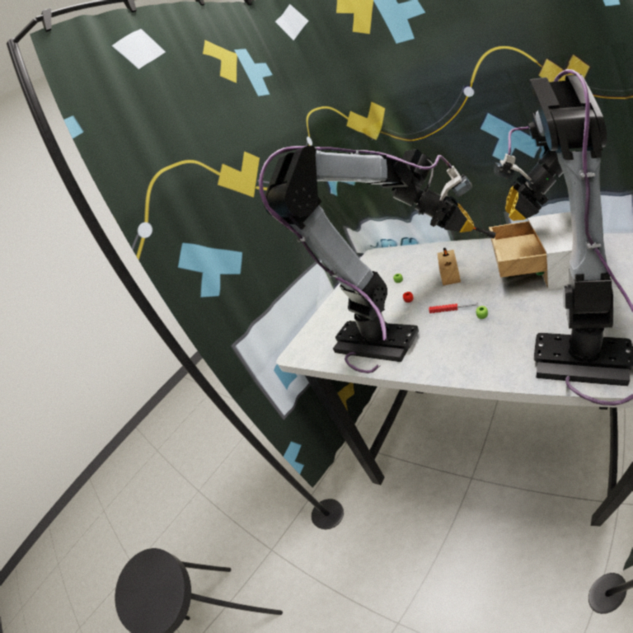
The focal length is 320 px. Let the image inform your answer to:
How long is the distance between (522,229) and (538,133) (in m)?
0.312

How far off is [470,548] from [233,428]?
142.3cm

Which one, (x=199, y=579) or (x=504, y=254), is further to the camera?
(x=199, y=579)

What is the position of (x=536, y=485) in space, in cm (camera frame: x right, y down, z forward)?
(79.4, 60.7, 86.9)

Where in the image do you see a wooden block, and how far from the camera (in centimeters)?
(447,277), 79.8 centimeters

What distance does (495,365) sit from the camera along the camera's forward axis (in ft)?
1.776

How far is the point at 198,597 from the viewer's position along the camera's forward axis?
2.149 ft

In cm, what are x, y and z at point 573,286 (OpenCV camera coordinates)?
(40.5, -4.7, 39.9)

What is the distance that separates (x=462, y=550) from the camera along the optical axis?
81.6 centimetres

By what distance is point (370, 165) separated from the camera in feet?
1.932

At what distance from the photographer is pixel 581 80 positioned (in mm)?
242

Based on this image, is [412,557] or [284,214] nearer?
[284,214]

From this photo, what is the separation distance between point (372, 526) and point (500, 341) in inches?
34.85

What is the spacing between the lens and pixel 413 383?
602 mm

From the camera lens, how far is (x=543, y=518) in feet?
2.497

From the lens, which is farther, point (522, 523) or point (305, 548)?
point (305, 548)

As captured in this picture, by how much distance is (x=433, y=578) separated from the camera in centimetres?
78.0

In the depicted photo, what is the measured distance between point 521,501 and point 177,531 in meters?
1.558
